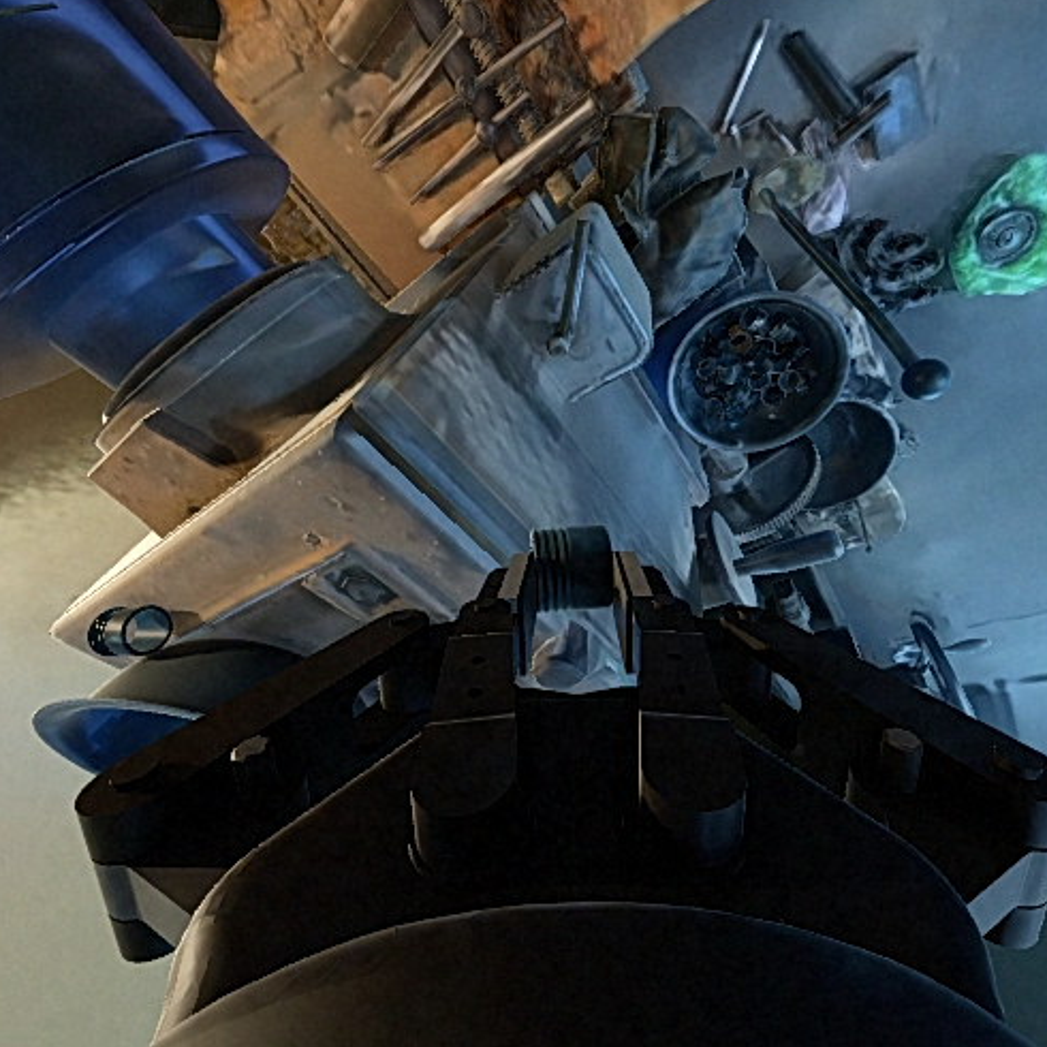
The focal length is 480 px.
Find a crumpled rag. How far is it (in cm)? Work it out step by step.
Pixel: (667, 244)
Edges: (613, 195), (734, 250)
Apparent size = √((734 − 613)² + (250 − 195)²) = 133 px
Real size ≈ 13.0 cm
Distance = focal length × real size / apparent size = 480 × 13.0 / 133 = 46.9 cm
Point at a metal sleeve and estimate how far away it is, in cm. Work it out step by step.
Pixel: (586, 571)
Edges: (569, 525), (577, 610)
Apparent size = √((577 − 569)² + (610 − 525)²) = 85 px
Real size ≈ 2.8 cm
Distance = focal length × real size / apparent size = 480 × 2.8 / 85 = 15.8 cm
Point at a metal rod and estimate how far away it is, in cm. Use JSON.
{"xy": [464, 24], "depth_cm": 47.5}
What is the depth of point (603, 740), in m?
0.072
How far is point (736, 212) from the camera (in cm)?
44.8
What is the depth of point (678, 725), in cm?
6.2
